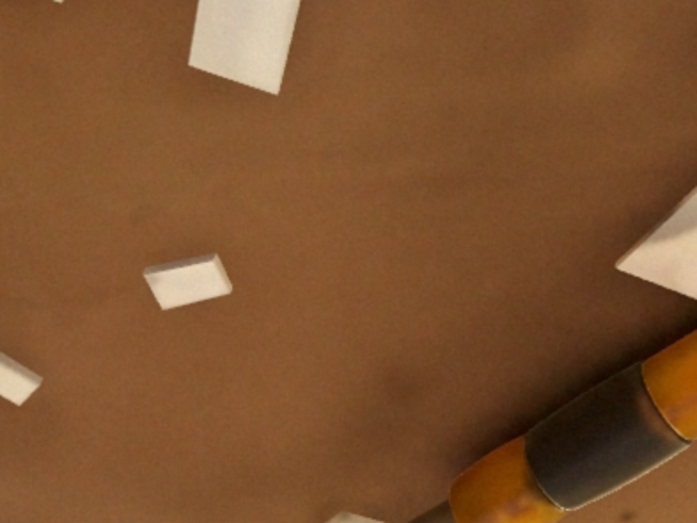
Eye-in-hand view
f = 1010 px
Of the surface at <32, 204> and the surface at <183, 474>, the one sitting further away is the surface at <183, 474>.
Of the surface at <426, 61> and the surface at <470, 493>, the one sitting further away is the surface at <470, 493>.
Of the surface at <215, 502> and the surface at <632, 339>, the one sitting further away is the surface at <215, 502>.
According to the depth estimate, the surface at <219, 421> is 7.1 inches from the camera.
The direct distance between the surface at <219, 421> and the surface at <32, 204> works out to 1.9 inches.
